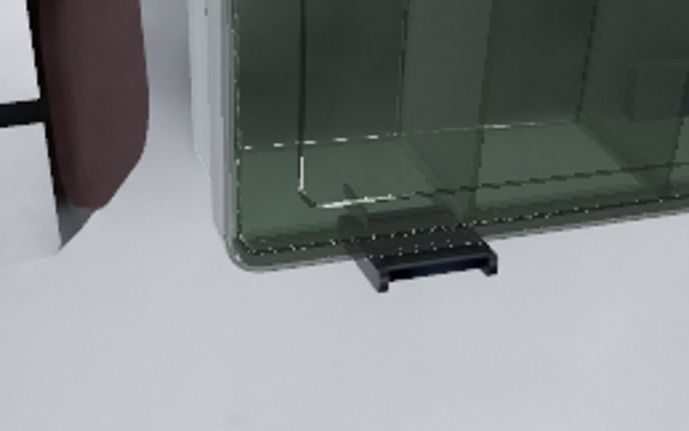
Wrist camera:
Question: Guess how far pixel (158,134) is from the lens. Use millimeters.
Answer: 240 millimeters.

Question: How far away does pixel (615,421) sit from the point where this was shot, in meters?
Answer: Somewhere near 0.334 meters.

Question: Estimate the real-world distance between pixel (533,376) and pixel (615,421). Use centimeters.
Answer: That's roughly 4.2 centimeters.

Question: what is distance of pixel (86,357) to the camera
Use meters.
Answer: Roughly 0.261 meters.

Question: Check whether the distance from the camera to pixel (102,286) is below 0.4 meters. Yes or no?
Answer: yes

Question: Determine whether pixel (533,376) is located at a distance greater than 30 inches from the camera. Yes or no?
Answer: no

